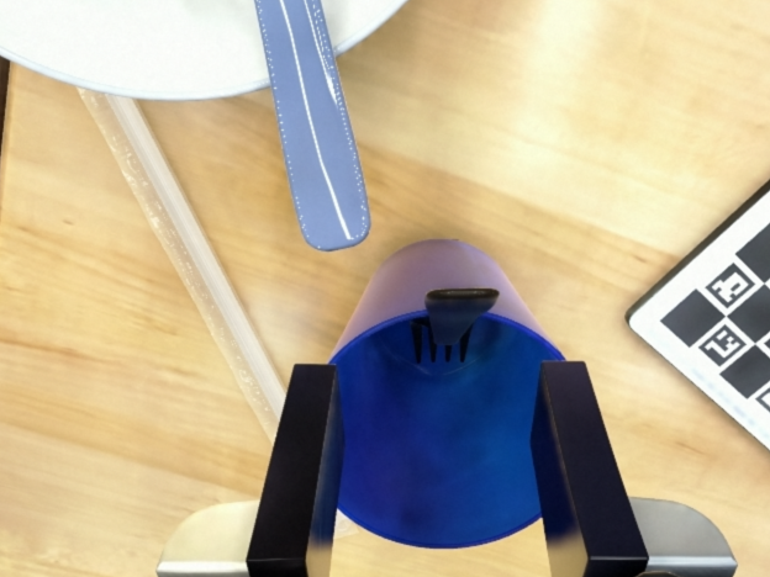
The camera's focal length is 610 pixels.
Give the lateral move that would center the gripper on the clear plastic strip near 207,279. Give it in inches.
3.6 in left
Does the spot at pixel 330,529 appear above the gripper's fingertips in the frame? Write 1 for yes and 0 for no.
0
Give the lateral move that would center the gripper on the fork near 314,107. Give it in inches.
1.2 in left
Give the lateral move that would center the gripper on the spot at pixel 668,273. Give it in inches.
4.0 in right
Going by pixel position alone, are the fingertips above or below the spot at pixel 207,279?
below
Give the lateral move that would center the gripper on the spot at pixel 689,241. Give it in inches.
4.2 in right
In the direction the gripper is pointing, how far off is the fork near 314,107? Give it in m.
0.069 m
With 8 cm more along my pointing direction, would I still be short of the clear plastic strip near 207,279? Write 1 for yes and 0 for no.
1
